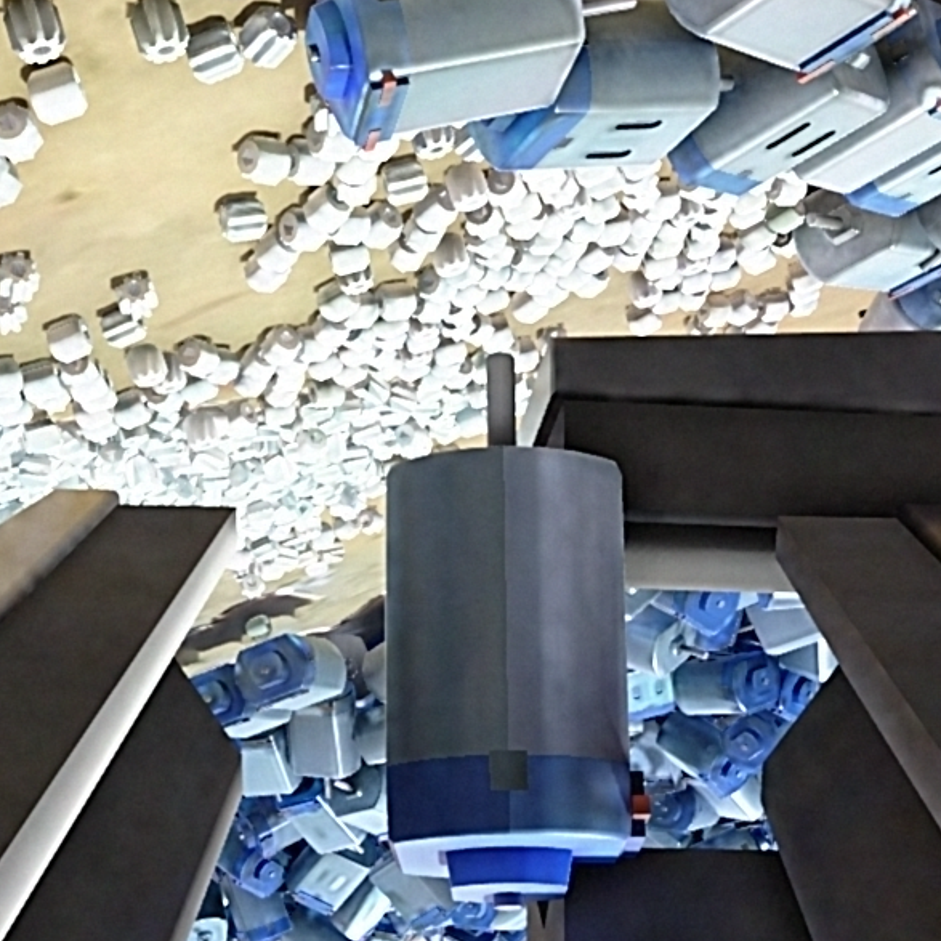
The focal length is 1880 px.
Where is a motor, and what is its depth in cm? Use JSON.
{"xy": [525, 528], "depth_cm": 11.2}
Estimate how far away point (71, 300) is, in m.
0.25
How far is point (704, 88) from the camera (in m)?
0.22
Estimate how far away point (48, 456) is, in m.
0.30
